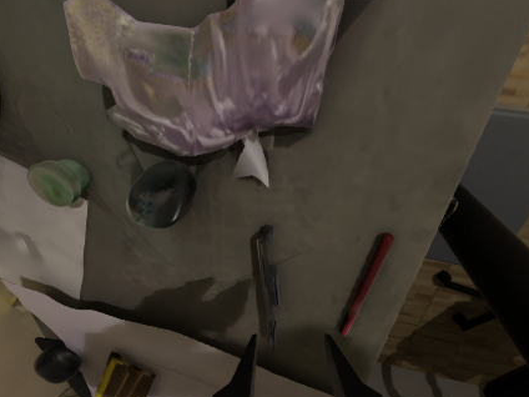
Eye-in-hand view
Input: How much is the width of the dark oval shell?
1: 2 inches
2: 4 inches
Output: 1
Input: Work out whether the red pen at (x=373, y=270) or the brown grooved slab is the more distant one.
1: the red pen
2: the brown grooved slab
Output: 2
